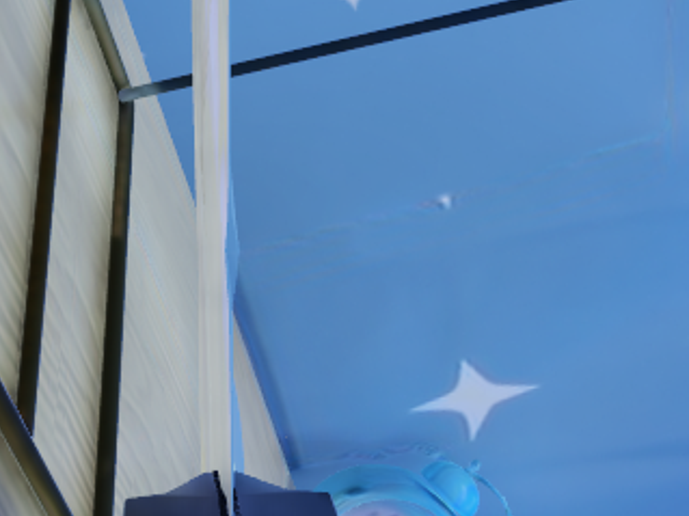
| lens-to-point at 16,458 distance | 39.2 centimeters |
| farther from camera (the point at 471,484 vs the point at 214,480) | the point at 471,484 |
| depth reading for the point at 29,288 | 42.5 centimeters |
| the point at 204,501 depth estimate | 19.8 centimeters |
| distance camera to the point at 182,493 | 20.5 centimeters |
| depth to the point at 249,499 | 19.9 centimeters |
